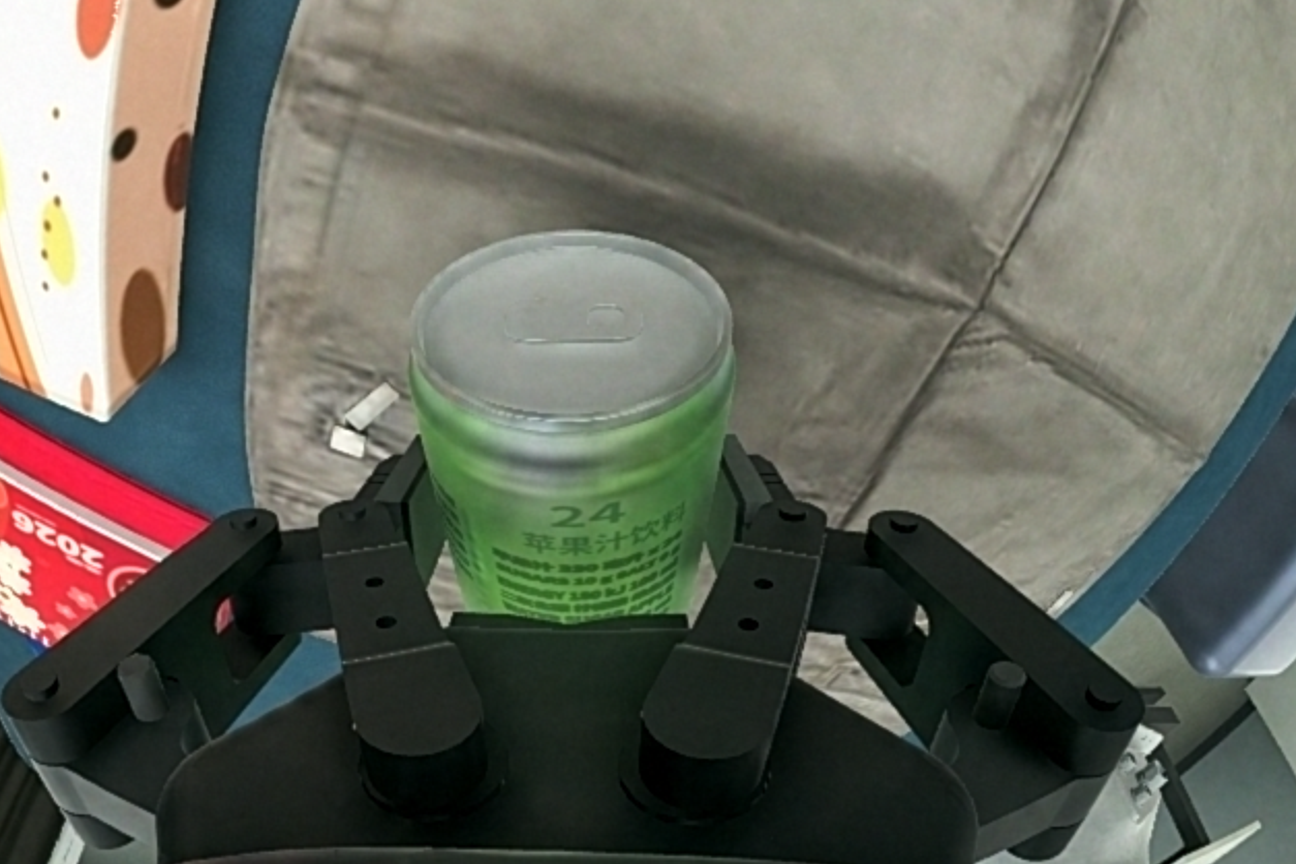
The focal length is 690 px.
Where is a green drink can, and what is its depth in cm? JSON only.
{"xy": [538, 478], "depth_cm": 9.8}
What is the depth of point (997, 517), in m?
0.245
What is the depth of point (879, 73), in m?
0.166
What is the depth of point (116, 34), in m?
0.121
